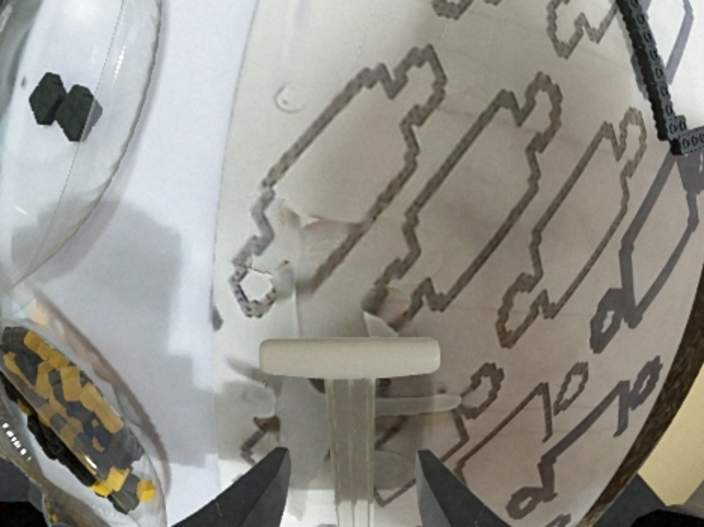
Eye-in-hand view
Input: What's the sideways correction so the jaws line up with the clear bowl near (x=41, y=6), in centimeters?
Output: 14.2 cm left
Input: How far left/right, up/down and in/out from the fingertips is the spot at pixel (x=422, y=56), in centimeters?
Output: 2.1 cm right; 12.8 cm up; 1.1 cm forward
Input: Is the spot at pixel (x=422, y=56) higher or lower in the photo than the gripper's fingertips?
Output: higher
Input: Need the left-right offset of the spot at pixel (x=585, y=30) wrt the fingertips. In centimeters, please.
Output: 8.3 cm right
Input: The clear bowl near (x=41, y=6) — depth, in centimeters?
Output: 8.8 cm
